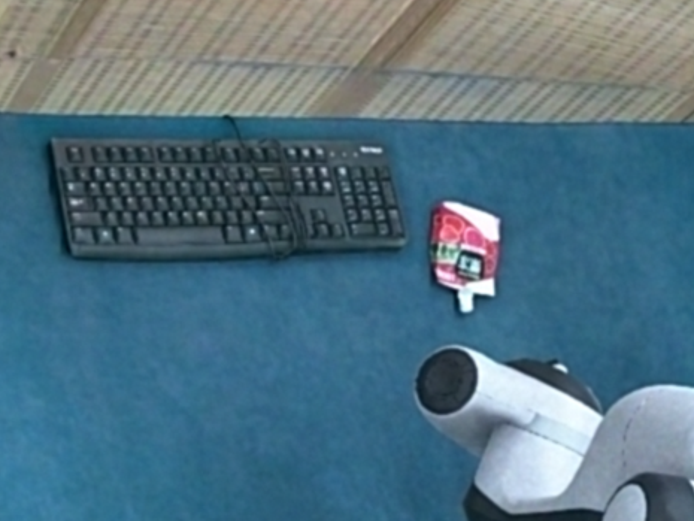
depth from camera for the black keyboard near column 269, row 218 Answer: ~253 cm
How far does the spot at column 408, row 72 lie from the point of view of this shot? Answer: ~324 cm
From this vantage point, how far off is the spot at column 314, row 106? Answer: ~333 cm
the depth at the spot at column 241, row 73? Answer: ~318 cm
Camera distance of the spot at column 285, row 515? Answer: ~239 cm
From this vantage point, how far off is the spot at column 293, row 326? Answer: ~250 cm
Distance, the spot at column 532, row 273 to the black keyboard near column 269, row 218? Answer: ~37 cm
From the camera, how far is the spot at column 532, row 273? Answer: ~270 cm
